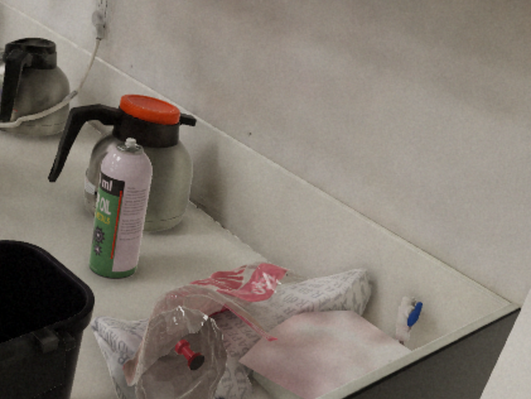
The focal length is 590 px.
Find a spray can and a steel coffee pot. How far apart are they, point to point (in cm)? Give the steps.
Spray can: at (128, 186), depth ≈ 71.6 cm
Steel coffee pot: at (18, 71), depth ≈ 105.6 cm
Difference across the image ≈ 35.2 cm
Depth difference = 105.6 - 71.6 = 34.0 cm
Straight-line distance = √(difference across the image² + depth difference²) = √(35.2² + 34.0²) = 48.9 cm
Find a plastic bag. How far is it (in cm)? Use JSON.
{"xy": [172, 385], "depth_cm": 48.9}
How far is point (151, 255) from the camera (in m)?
0.846
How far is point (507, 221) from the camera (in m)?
0.636
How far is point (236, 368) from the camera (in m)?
0.621
